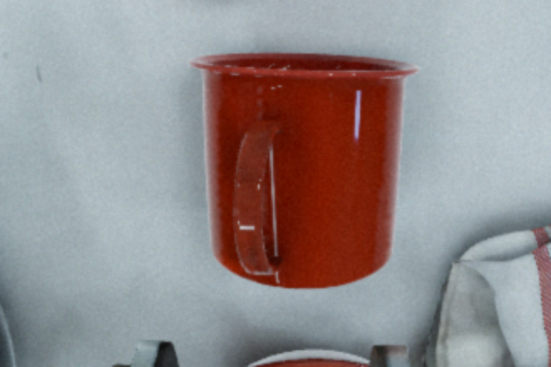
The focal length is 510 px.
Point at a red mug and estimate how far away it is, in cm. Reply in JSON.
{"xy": [317, 178], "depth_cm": 17.2}
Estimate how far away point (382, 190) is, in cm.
18.6
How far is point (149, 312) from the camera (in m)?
0.27
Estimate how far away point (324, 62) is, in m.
0.24
